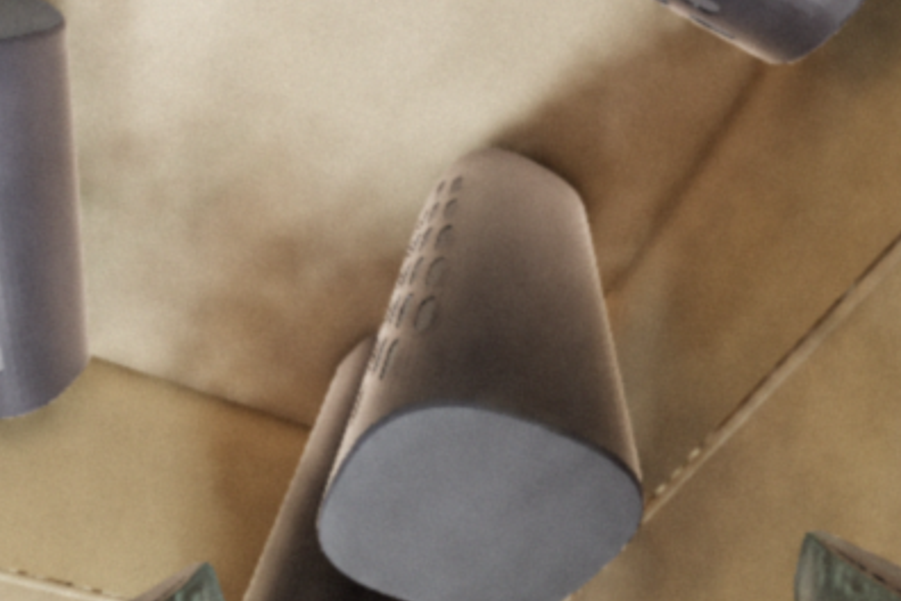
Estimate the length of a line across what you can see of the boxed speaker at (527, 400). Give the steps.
Real size ≈ 8.6 cm
Edges: (375, 348), (632, 436)
Size in pixels = √((632 - 375)² + (436 - 348)²) = 272 px
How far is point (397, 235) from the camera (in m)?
0.339
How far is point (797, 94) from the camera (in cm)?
24.2
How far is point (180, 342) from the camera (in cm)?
39.3
